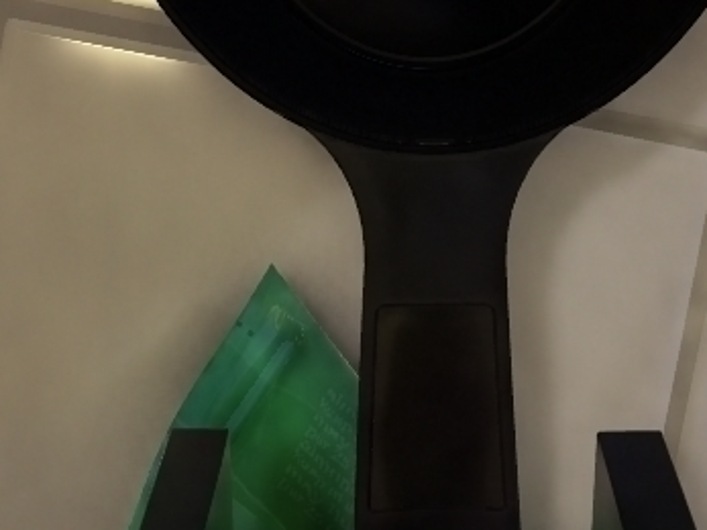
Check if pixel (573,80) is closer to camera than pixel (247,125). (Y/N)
Y.

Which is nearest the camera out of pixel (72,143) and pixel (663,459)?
Pixel (663,459).

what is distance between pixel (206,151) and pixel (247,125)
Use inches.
0.3 inches.

